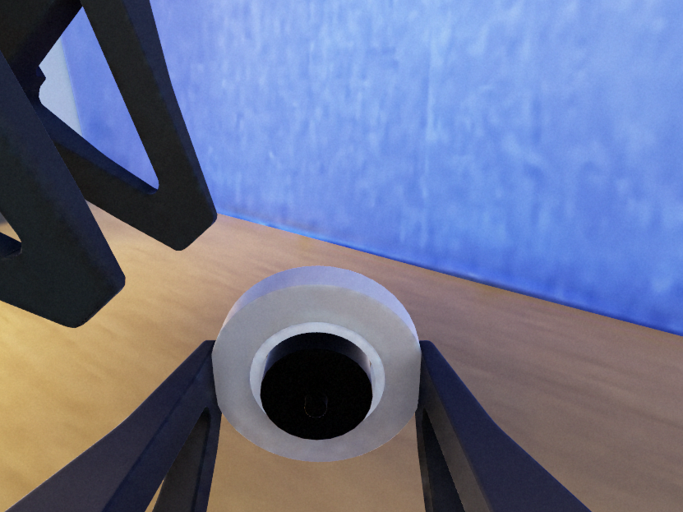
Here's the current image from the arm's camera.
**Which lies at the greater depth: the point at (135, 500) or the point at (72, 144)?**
the point at (72, 144)

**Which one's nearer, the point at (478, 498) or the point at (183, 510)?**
the point at (478, 498)

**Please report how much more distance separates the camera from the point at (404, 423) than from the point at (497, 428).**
0.035 m

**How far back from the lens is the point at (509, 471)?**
0.070 m

